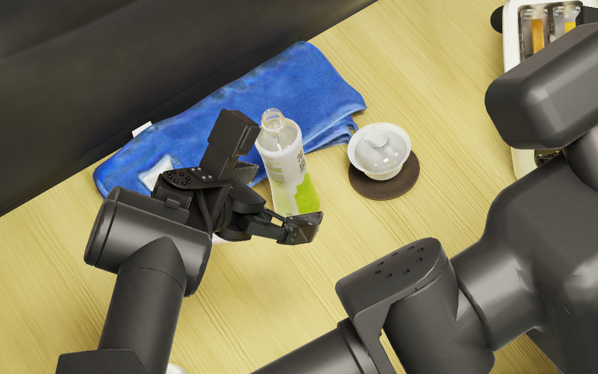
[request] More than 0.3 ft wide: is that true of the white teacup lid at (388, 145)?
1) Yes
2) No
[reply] 2
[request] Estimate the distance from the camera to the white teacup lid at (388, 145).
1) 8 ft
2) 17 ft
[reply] 1
